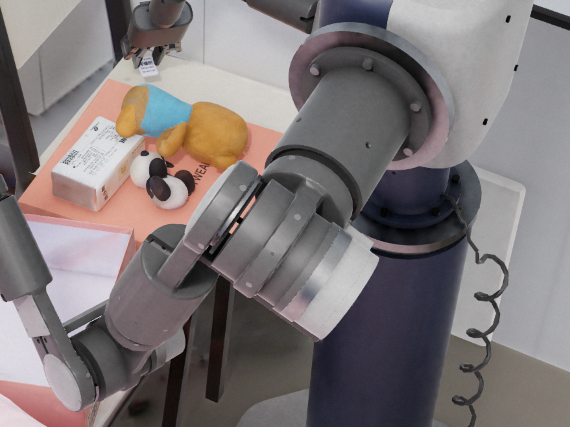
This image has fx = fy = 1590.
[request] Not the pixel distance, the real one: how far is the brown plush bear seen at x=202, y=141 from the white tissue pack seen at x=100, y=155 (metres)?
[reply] approx. 0.15 metres
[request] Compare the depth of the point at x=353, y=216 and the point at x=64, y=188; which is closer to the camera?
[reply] the point at x=353, y=216
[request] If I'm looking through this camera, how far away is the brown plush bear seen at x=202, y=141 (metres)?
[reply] approx. 2.39 metres
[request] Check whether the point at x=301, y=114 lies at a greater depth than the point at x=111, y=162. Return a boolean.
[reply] false
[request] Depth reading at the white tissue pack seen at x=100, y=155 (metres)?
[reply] approx. 2.38 metres
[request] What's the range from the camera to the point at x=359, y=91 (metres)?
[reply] approx. 1.53 metres
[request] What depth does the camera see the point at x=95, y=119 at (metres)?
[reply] approx. 2.44 metres
